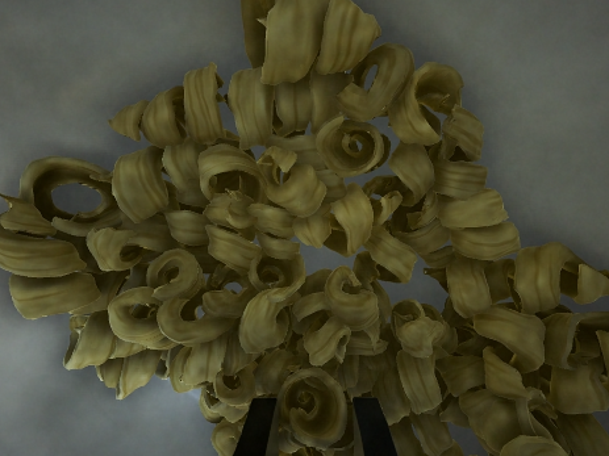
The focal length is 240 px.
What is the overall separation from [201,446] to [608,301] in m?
0.15

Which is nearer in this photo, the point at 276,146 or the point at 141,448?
the point at 276,146

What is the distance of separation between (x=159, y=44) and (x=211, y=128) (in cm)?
2.3

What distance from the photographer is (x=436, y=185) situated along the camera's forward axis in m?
0.07

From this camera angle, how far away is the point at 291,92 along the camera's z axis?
0.06m

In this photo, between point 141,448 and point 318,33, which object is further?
point 141,448

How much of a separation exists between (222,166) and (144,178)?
0.073 feet

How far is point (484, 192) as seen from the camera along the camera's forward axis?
0.07m

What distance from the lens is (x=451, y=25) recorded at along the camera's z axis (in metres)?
0.06

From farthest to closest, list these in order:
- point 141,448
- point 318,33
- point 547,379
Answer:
1. point 141,448
2. point 547,379
3. point 318,33

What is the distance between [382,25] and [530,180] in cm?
6.2

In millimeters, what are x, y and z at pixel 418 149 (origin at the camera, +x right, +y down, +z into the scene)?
(32, -22, 66)

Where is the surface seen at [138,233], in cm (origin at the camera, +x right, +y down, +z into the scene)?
(-4.9, 0.2, 7.5)

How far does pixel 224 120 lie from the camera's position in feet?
0.26

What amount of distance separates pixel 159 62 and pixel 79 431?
0.12 meters

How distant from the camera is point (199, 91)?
61 mm

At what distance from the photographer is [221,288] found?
82 mm

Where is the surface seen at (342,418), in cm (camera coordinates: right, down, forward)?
(1.1, 5.2, 6.6)

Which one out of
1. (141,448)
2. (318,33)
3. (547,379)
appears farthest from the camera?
(141,448)

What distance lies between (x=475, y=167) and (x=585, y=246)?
0.04 meters

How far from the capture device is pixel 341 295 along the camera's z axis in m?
0.07

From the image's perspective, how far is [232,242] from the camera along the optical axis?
74mm
